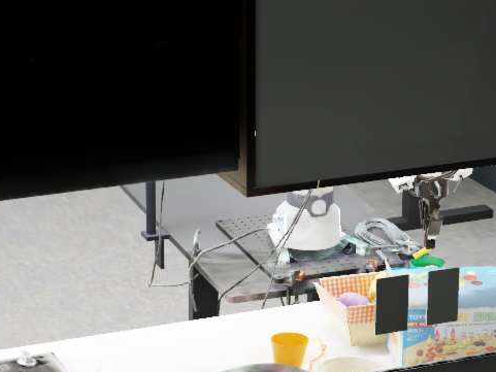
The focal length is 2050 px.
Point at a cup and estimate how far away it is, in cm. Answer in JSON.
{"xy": [288, 350], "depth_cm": 421.4}
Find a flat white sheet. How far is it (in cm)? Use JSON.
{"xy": [101, 370], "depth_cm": 430.0}
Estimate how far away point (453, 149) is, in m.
3.91
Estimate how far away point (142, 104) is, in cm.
364.6
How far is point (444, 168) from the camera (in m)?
3.92
